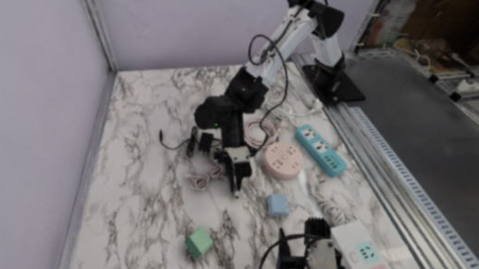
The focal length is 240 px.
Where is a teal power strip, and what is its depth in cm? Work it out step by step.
Location: (324, 149)
Edges: (297, 127), (341, 173)
Size in the image = sqrt((341 - 297)**2 + (173 - 127)**2) = 64 px
True size ~ 16.7 cm
Depth = focal length * true size / size in the image = 240 * 16.7 / 64 = 62.6 cm
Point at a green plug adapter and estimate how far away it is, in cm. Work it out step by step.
Location: (205, 242)
Edges: (187, 237), (203, 253)
Size in the image = sqrt((203 - 187)**2 + (253 - 237)**2) = 23 px
True size ~ 4.4 cm
Depth = focal length * true size / size in the image = 240 * 4.4 / 23 = 45.9 cm
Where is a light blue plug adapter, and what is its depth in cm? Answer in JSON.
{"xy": [276, 209], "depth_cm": 54.2}
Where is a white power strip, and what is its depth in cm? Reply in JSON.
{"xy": [357, 252], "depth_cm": 48.5}
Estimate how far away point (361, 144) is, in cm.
72.5
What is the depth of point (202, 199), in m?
0.578
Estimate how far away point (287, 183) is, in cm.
61.6
